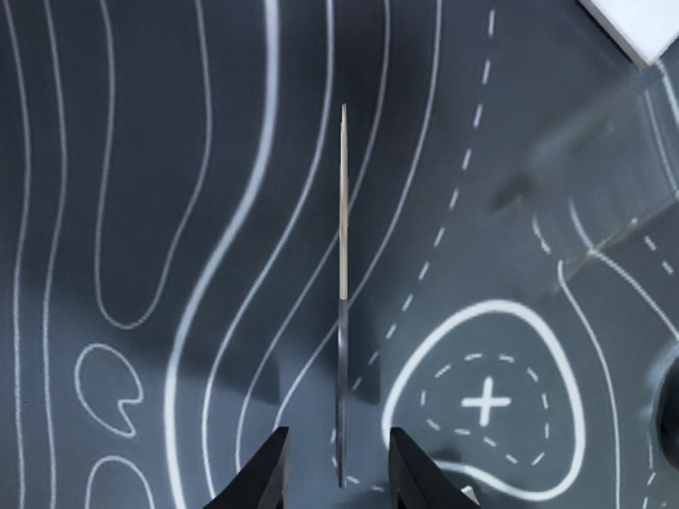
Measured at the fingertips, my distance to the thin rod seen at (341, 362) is 2.1 centimeters.
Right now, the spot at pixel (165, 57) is 10.4 centimeters from the gripper tips.
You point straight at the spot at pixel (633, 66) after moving 6.8 centimeters to the right and 9.4 centimeters up.
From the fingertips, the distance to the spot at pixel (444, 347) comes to 3.9 centimeters.
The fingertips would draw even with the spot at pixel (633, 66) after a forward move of 1.3 centimeters.
